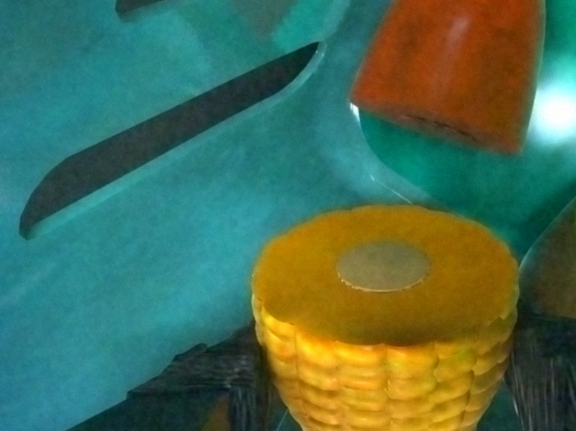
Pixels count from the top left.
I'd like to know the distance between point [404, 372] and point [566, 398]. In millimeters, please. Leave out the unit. 20
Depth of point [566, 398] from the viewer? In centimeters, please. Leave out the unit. 11.8
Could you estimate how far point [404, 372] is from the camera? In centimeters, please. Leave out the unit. 12.3
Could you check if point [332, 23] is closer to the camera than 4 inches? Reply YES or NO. NO.
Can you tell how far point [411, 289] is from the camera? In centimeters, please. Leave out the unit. 13.3
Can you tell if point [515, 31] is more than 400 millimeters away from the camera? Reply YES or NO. NO.
